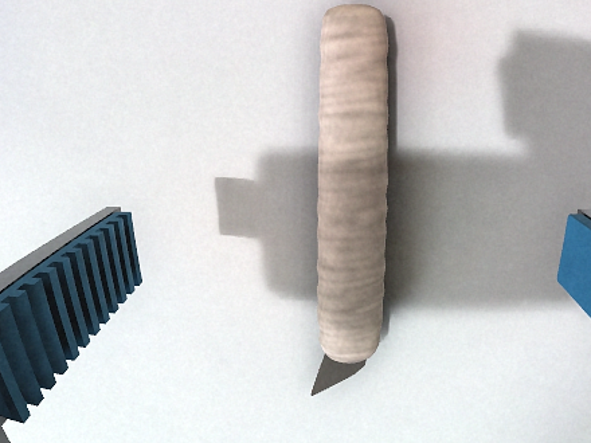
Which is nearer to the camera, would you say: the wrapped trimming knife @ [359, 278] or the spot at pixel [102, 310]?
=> Going with the spot at pixel [102, 310].
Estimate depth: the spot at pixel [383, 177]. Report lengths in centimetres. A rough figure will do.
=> Around 11 centimetres.
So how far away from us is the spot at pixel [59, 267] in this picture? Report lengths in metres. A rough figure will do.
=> Maybe 0.06 metres.
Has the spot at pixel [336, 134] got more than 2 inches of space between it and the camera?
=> yes
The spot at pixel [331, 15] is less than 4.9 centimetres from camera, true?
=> no
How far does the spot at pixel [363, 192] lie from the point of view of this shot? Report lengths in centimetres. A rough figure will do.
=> I'd say 11 centimetres.
